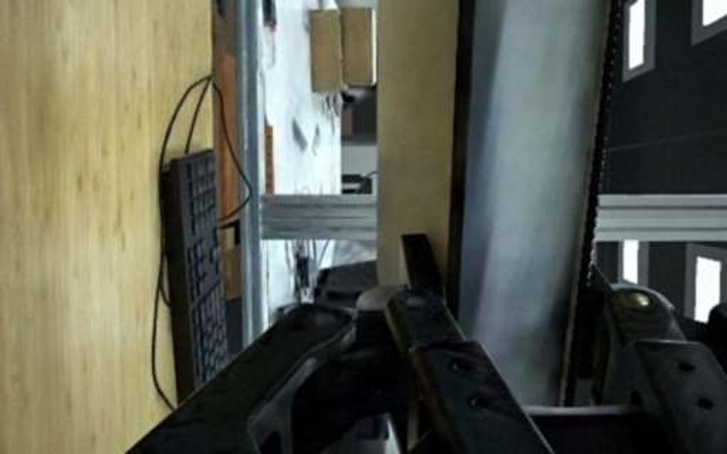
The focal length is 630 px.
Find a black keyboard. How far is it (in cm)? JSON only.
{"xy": [192, 172], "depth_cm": 62.8}
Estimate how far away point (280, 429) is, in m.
0.103
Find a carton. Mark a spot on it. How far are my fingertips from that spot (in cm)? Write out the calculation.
Where the fingertips would meet: pixel (482, 265), depth: about 17.3 cm
Carton: pixel (355, 48), depth: about 156.1 cm
Forward = object depth - fingertip depth = 156.1 - 17.3 = 138.8 cm
Right of the fingertips: about -5.2 cm
Down from the fingertips: about -45.0 cm
Straight-line distance = sqrt(forward^2 + right^2 + down^2) = sqrt(138.8^2 + (-5.2)^2 + (-45.0)^2) = 146.0 cm
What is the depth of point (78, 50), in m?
0.458
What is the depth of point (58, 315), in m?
0.434
